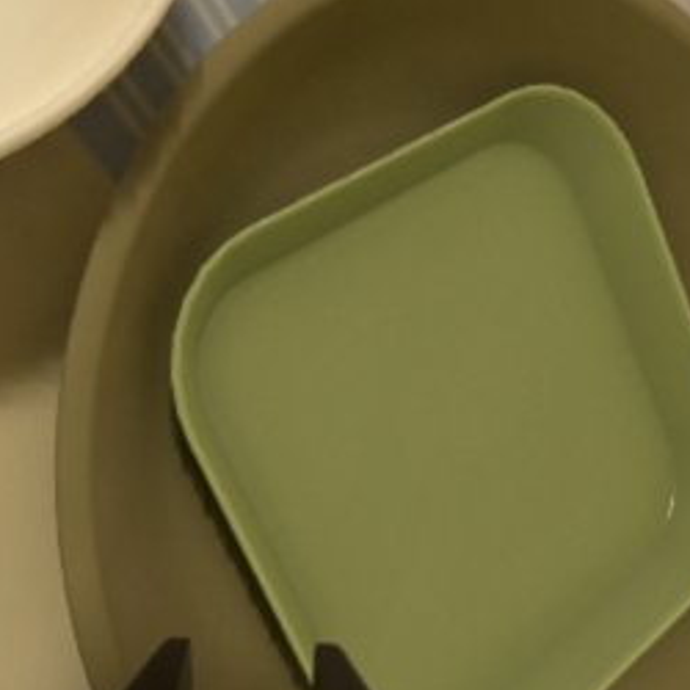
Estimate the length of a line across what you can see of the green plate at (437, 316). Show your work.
Actual span ~ 13.5 cm
Edges: (348, 176), (608, 687)
Span in the image = sqrt((608 - 348)**2 + (687 - 176)**2) = 573 px
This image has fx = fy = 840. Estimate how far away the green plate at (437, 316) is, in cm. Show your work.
Depth = focal length * actual span / span in the image = 840 * 13.5 / 573 = 19.8 cm
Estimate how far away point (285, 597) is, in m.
0.167
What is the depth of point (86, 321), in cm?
13.0
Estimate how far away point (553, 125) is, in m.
0.201
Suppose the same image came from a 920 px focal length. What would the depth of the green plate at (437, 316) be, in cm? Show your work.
Depth = focal length * actual span / span in the image = 920 * 13.5 / 573 = 21.7 cm
